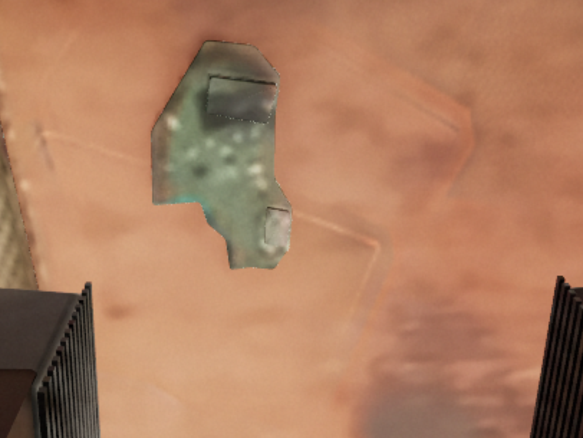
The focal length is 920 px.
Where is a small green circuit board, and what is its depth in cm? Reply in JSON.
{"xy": [200, 158], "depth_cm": 16.3}
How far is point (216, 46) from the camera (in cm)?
15.6
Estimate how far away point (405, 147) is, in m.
0.164
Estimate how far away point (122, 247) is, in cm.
17.1
